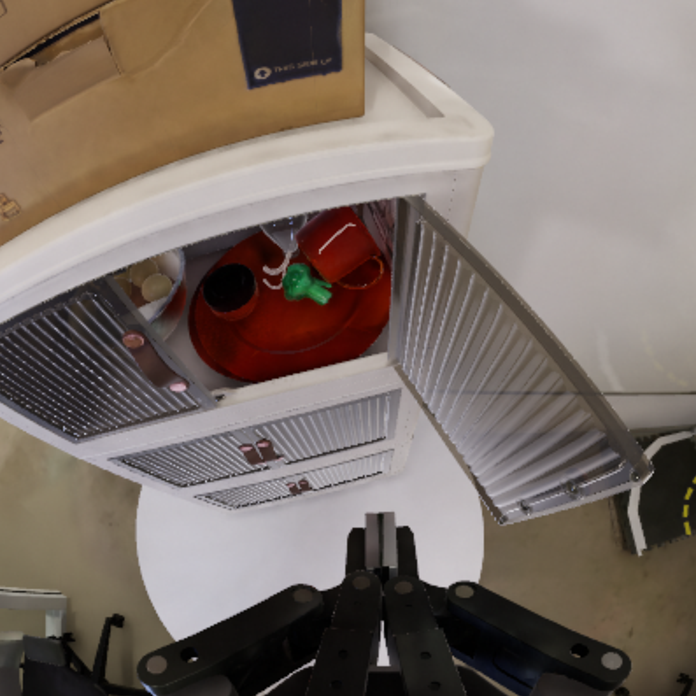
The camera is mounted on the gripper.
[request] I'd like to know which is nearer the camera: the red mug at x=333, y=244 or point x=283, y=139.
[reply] point x=283, y=139
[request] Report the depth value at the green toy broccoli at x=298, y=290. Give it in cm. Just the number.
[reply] 42.5
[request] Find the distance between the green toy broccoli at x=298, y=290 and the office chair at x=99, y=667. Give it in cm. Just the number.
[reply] 193.7
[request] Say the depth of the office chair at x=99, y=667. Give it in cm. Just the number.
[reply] 98.0
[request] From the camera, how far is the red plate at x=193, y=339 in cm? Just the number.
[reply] 43.5
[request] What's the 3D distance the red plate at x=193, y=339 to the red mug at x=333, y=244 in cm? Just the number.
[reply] 20.5
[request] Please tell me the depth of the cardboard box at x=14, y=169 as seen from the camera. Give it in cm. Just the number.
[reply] 14.3
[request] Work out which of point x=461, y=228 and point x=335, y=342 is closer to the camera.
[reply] point x=461, y=228
